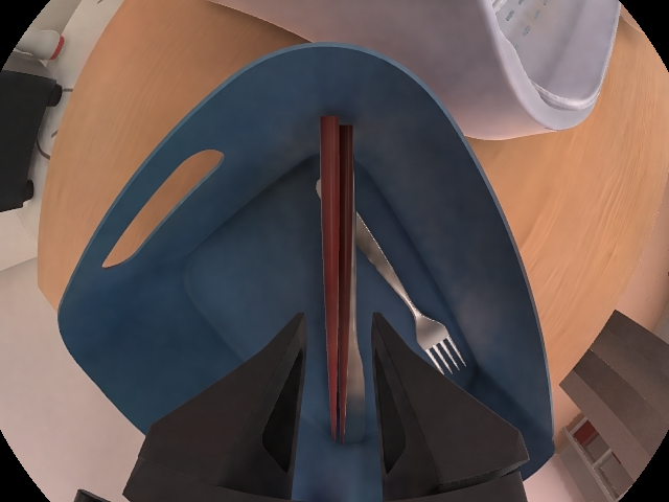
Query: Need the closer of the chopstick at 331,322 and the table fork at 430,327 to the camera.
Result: the chopstick
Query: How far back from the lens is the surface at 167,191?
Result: around 15.4 cm
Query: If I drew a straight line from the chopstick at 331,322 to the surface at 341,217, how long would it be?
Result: around 5.1 cm
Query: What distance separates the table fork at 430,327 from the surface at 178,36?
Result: around 28.3 cm
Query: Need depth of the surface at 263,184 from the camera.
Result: around 13.7 cm
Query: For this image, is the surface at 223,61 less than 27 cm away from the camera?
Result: yes
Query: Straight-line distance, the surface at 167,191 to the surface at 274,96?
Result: around 13.6 cm
